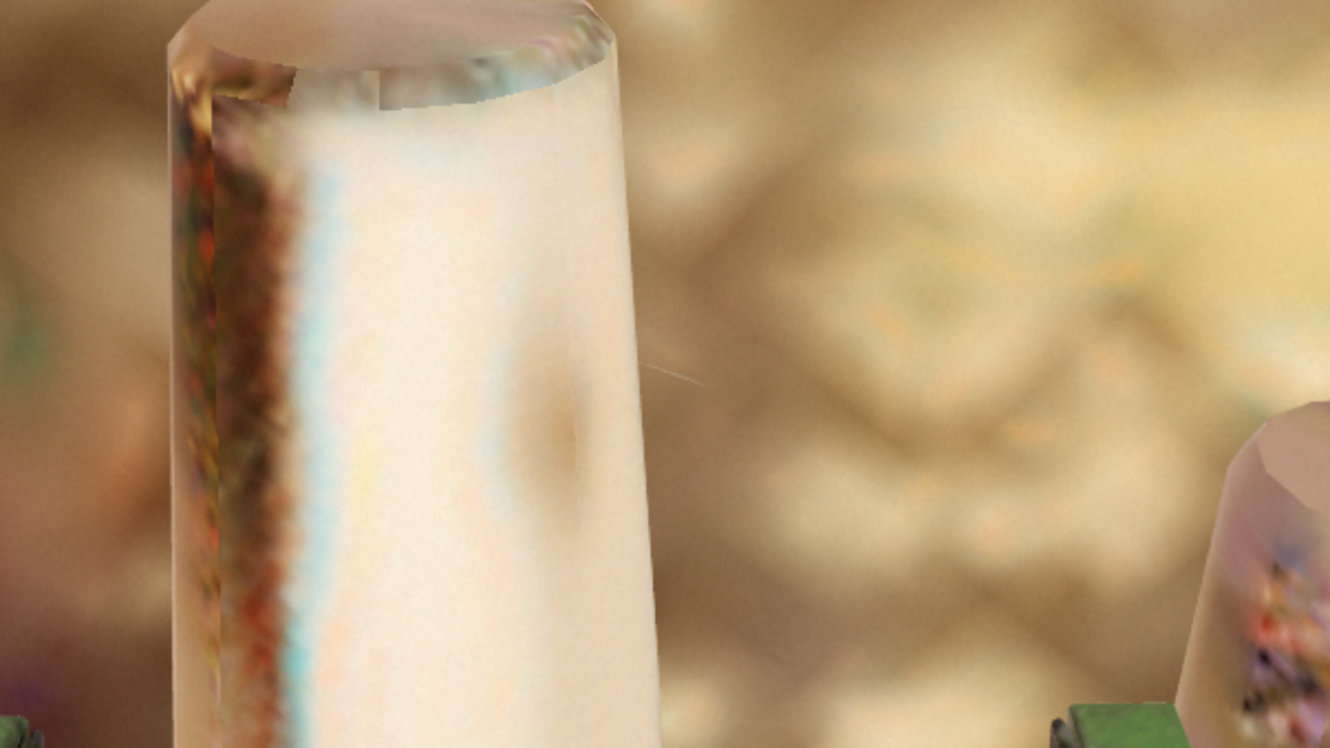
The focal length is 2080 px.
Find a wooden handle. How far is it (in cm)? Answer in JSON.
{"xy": [499, 724], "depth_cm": 15.7}
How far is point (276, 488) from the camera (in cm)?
15.2
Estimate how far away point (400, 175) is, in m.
0.144
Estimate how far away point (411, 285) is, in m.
0.146
